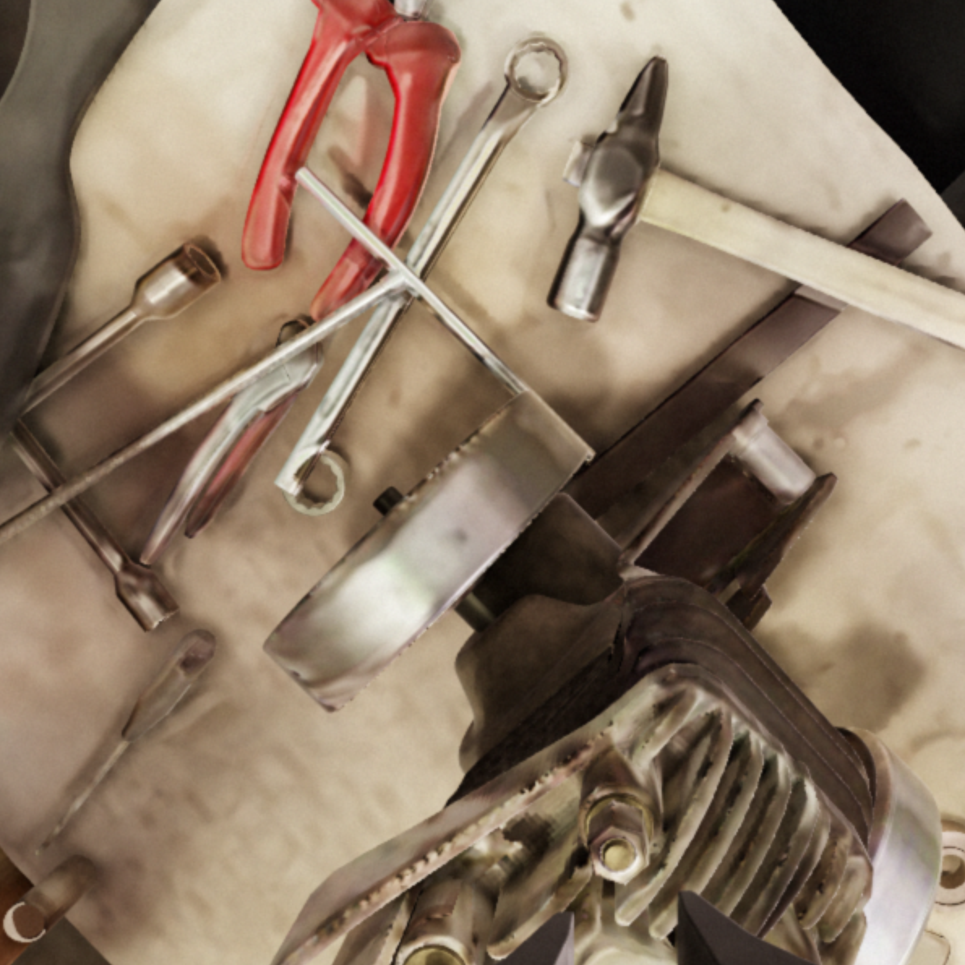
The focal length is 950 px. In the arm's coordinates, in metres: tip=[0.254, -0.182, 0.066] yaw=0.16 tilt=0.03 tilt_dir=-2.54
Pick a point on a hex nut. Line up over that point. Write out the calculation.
Hex nut: pixel (617, 823)
Where the gripper would land: (628, 866)
Error right in the picture ≈ -0.002 m
Error up in the picture ≈ 0.008 m
Picture right, in the arm's axes = (cos(yaw), sin(yaw)) = (cos(0.16), sin(0.16)) = (0.987, 0.159)
Picture up, in the arm's axes = (-sin(yaw), cos(yaw)) = (-0.159, 0.987)
Move = error right × picture right + error up × picture up = -0.002 × (0.987, 0.159) + 0.008 × (-0.159, 0.987) = (-0.003, 0.008) m
Target = tip + move = (0.254, -0.182) + (-0.003, 0.008) = (0.251, -0.174) m
Length of the move = √((-0.003)² + 0.008²) = 0.009 m
Lined up before the move (within 0.02 m)? 0.009 < 0.02, so yes
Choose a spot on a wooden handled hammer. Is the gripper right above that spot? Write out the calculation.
Wooden handled hammer: pixel (581, 289)
Where the gripper would land: (628, 866)
Error right in the picture ≈ -0.022 m
Error up in the picture ≈ 0.117 m
Picture right, in the arm's axes = (cos(yaw), sin(yaw)) = (cos(0.16), sin(0.16)) = (0.987, 0.159)
Picture up, in the arm's axes = (-sin(yaw), cos(yaw)) = (-0.159, 0.987)
Move = error right × picture right + error up × picture up = -0.022 × (0.987, 0.159) + 0.117 × (-0.159, 0.987) = (-0.040, 0.112) m
Target = tip + move = (0.254, -0.182) + (-0.040, 0.112) = (0.214, -0.070) m
Length of the move = √((-0.040)² + 0.112²) = 0.119 m
Lined up (within 0.02 m)? 0.119 ≥ 0.02, so no
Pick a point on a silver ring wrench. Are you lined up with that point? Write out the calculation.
Silver ring wrench: pixel (451, 203)
Where the gripper would land: (628, 866)
Error right in the picture ≈ -0.074 m
Error up in the picture ≈ 0.152 m
Picture right, in the arm's axes = (cos(yaw), sin(yaw)) = (cos(0.16), sin(0.16)) = (0.987, 0.159)
Picture up, in the arm's axes = (-sin(yaw), cos(yaw)) = (-0.159, 0.987)
Move = error right × picture right + error up × picture up = -0.074 × (0.987, 0.159) + 0.152 × (-0.159, 0.987) = (-0.097, 0.138) m
Target = tip + move = (0.254, -0.182) + (-0.097, 0.138) = (0.157, -0.044) m
Length of the move = √((-0.097)² + 0.138²) = 0.169 m
Lined up (within 0.02 m)? 0.169 ≥ 0.02, so no
